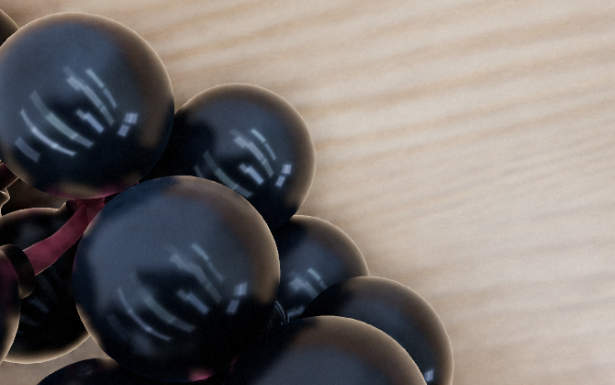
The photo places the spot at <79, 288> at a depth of 7 centimetres.
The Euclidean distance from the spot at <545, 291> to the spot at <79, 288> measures 8 centimetres.
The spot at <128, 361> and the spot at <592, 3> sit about 9 centimetres from each other.
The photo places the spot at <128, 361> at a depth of 7 centimetres.
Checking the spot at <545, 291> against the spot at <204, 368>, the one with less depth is the spot at <204, 368>.
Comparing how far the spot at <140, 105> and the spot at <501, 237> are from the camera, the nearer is the spot at <140, 105>.
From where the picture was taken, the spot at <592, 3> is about 12 centimetres away.
